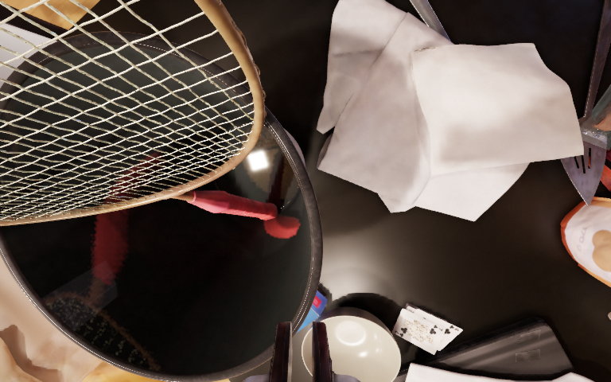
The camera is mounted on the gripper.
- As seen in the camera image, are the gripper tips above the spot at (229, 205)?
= no
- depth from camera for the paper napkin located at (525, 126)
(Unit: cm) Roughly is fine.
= 33
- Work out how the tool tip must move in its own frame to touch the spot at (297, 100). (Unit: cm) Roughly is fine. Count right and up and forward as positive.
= -1, 13, 33
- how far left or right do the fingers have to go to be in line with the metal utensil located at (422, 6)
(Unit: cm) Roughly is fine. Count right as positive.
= 16
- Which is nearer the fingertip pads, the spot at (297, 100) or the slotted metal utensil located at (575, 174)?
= spot at (297, 100)
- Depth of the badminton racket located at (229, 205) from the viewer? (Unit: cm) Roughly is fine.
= 32
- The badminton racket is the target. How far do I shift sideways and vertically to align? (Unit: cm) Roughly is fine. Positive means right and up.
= -9, 0
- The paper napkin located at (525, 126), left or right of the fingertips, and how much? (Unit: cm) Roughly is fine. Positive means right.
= 27
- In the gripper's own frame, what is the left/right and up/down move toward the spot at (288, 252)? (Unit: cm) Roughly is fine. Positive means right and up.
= -2, -5
